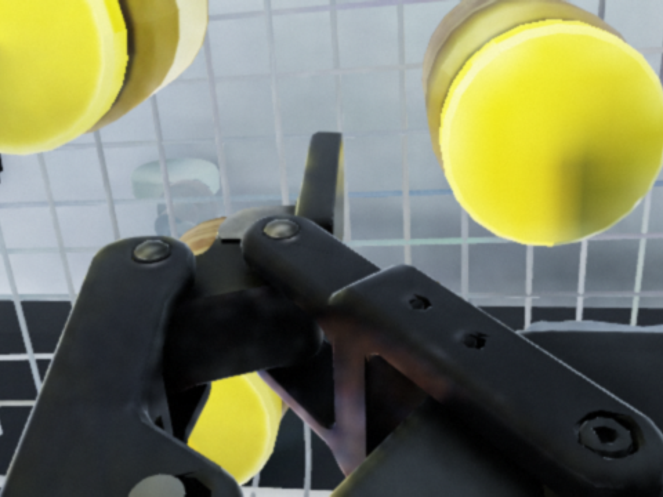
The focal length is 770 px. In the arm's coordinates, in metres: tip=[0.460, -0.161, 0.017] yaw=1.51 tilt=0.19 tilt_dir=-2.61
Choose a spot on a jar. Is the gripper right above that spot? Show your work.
Jar: at (508, 134)
Where the gripper would land: (529, 103)
Offset right in the image ≈ -0.005 m
Offset up in the image ≈ -0.009 m
Image right, in the arm's axes = (cos(yaw), sin(yaw)) = (cos(1.51), sin(1.51)) = (0.061, 0.998)
Image up, in the arm's axes = (-sin(yaw), cos(yaw)) = (-0.998, 0.061)
Move = offset right * image right + offset up * image up = -0.005 * (0.061, 0.998) + (-0.009) * (-0.998, 0.061) = (0.009, -0.006) m
New position = tip + move = (0.460, -0.161) + (0.009, -0.006) = (0.469, -0.167) m
Distance to move = sqrt(0.009^2 + (-0.006)^2) = 0.011 m
Lined up (within 0.02 m)? 0.011 < 0.02, so yes
